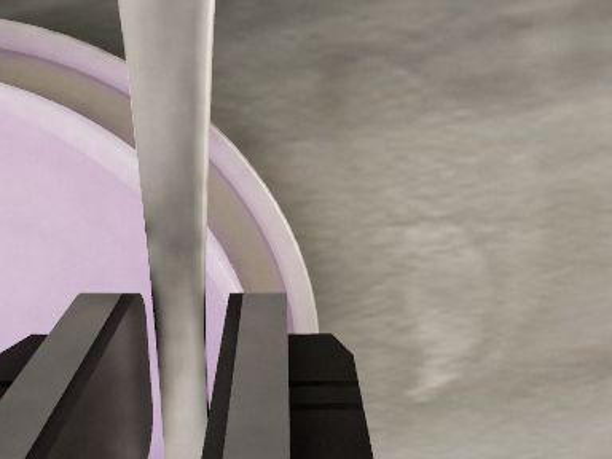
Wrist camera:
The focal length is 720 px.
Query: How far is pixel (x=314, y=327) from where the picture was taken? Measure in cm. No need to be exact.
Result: The camera is 18 centimetres from pixel (x=314, y=327).
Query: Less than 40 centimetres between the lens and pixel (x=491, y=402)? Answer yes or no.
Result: Yes.
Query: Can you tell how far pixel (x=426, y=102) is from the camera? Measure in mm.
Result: About 195 millimetres from the camera.
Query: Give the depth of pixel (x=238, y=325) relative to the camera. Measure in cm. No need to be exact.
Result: 7 centimetres from the camera.
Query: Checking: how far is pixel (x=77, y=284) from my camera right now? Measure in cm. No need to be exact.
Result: The depth is 20 centimetres.
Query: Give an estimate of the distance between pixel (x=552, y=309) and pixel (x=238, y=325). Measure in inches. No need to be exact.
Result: That's roughly 6 inches.
